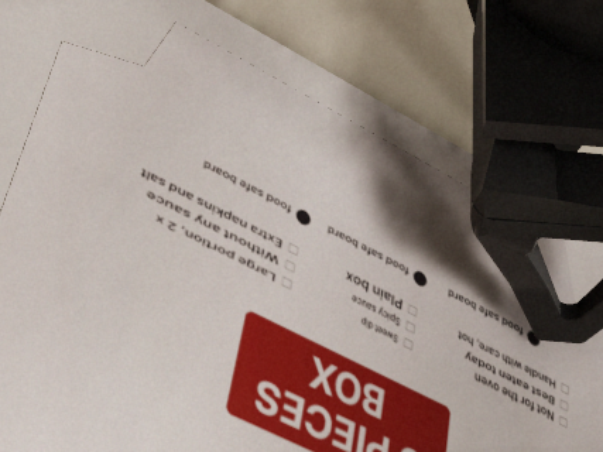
The spot at <260, 414> appears at a camera distance of 35.9 cm.
The spot at <252, 105> appears at a camera distance of 40.4 cm.
From the look of it, the spot at <243, 365> is 36.3 cm from the camera.
In camera coordinates, the spot at <304, 269> has a depth of 38.8 cm.
Going straight from the spot at <17, 36> to the spot at <260, 414> covers 11.5 cm.
The estimated depth of the spot at <17, 36> from the camera is 36.9 cm.
The spot at <134, 213> and the spot at <252, 105> are 5.8 cm apart.
From the look of it, the spot at <134, 213> is 36.4 cm from the camera.
